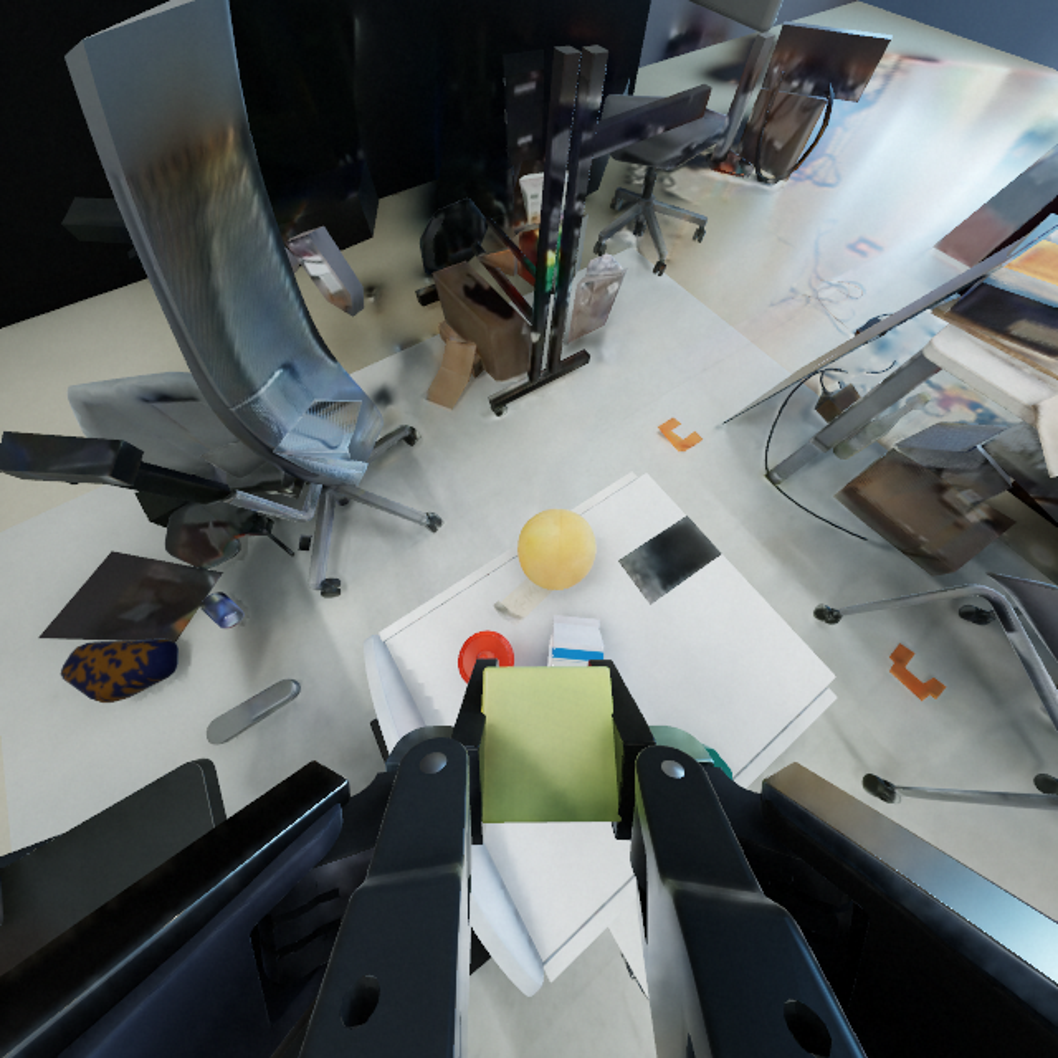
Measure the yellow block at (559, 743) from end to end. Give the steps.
Physical size ≈ 2.8 cm
Edges: (484, 745), (614, 743)
Size in pixels = √((614 − 484)² + (745 − 743)²) = 130 px
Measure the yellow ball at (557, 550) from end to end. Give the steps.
Physical size ≈ 6.5 cm
Edges: (557, 509), (557, 590)
Size in pixels = 590 − 509 = 81 px
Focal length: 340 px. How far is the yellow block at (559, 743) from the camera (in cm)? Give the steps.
Depth = focal length × physical size ÷ size in pixels = 340 × 2.8 ÷ 130 = 7.3 cm
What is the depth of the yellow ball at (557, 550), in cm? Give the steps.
Depth = focal length × physical size ÷ size in pixels = 340 × 6.5 ÷ 81 = 27.3 cm
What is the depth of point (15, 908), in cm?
30.6
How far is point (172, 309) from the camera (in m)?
0.40
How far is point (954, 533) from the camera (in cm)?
114.0
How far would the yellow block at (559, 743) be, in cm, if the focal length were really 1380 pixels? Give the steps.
Depth = focal length × physical size ÷ size in pixels = 1380 × 2.8 ÷ 130 = 29.7 cm
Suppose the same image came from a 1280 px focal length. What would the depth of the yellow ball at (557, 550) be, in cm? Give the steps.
Depth = focal length × physical size ÷ size in pixels = 1280 × 6.5 ÷ 81 = 102.7 cm
